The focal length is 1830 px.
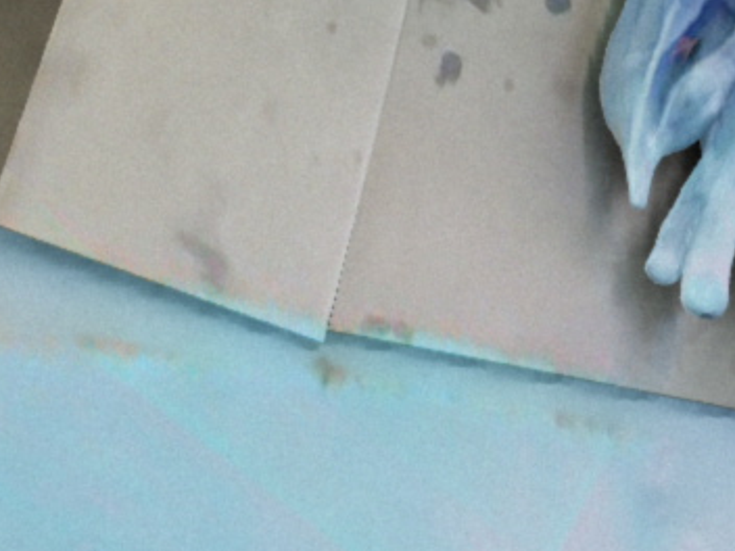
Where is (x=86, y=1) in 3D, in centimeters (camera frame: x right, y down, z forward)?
(-16.6, -16.3, 107.2)

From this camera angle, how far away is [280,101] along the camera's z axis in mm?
1080

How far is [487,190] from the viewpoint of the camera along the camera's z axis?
108.3 cm

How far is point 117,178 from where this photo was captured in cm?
104.0

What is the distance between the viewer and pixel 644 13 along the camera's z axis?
109.9cm

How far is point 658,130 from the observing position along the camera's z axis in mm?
1056

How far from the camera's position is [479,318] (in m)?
1.054

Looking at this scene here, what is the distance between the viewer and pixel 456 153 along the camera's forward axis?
1.089 metres

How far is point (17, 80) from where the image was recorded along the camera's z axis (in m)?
1.888

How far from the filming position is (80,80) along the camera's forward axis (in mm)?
1055
